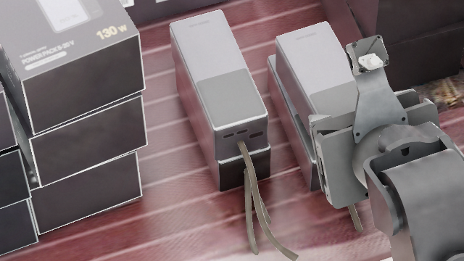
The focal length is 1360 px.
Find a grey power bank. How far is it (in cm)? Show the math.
Location: (199, 66)
Opposite edges: (210, 151), (268, 127)
Size in the image = sqrt((268 - 210)^2 + (151 - 127)^2) = 63 px
Real size ≈ 5.5 cm
Distance = focal length * real size / size in the image = 1360 * 5.5 / 63 = 118.7 cm
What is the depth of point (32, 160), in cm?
114.0
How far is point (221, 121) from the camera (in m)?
1.171
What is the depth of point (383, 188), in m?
1.010
